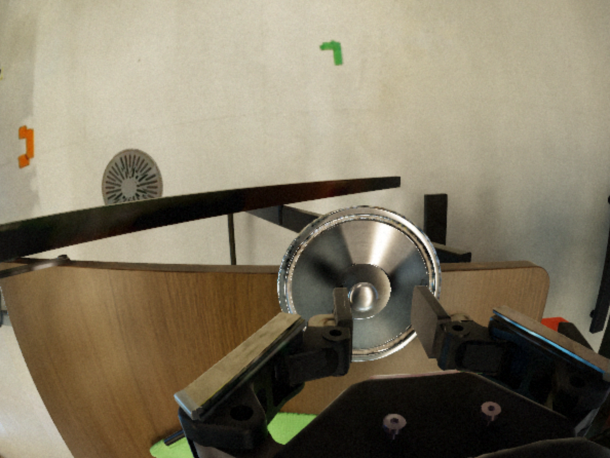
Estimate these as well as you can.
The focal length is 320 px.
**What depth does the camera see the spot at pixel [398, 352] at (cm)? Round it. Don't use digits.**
Nineteen centimetres.

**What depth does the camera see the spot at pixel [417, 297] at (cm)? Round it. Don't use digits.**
Fifteen centimetres.

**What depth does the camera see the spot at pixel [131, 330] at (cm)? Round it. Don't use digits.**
Twenty centimetres.

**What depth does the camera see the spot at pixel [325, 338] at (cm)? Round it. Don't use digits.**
Twelve centimetres.

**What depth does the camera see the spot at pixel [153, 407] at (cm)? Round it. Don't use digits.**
Twenty-one centimetres.

